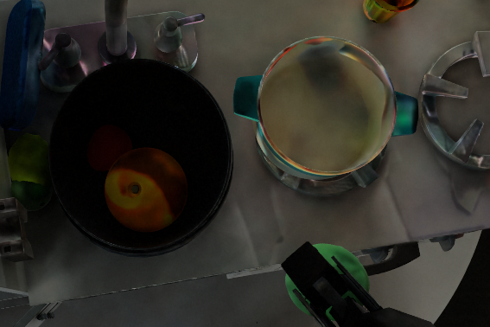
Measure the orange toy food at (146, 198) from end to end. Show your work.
True size ≈ 7.7 cm
Edge pixels: (146, 147), (146, 231)
Size in pixels = 231 - 147 = 84 px
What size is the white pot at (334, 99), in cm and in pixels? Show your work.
True size ≈ 13.2 cm
Edge pixels: (261, 147), (384, 67)
Size in pixels = √((384 - 261)² + (147 - 67)²) = 147 px
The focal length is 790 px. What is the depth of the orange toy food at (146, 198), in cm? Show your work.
Depth = focal length · true size / size in pixels = 790 · 7.7 / 84 = 72.4 cm
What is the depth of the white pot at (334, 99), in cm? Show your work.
Depth = focal length · true size / size in pixels = 790 · 13.2 / 147 = 70.9 cm
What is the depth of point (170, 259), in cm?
76.8
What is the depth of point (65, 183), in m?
0.740
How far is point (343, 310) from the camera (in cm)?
53.5
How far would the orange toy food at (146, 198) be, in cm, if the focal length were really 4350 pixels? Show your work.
Depth = focal length · true size / size in pixels = 4350 · 7.7 / 84 = 398.8 cm
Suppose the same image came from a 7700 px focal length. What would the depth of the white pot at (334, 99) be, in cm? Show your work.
Depth = focal length · true size / size in pixels = 7700 · 13.2 / 147 = 691.4 cm
